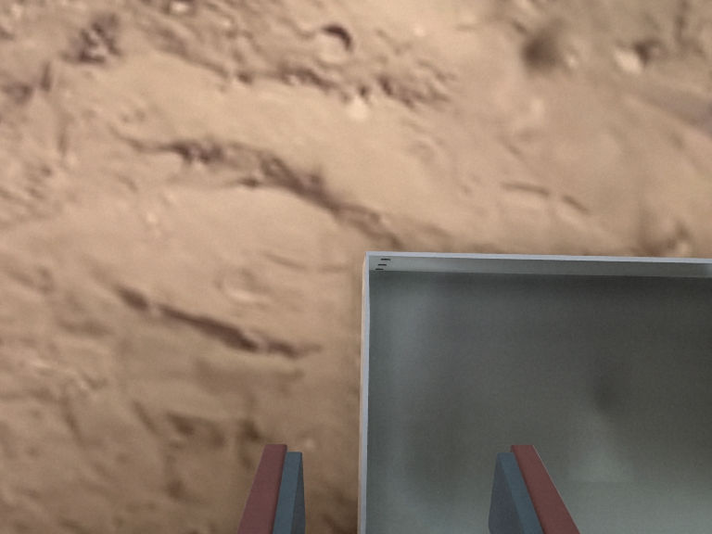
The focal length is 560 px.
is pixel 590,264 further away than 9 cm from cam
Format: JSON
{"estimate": true}
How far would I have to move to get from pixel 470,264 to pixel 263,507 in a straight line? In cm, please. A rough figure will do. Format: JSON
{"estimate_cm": 8}
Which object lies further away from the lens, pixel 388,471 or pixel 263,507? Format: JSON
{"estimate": "pixel 388,471"}
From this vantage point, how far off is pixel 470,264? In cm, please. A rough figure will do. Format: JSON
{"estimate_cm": 15}
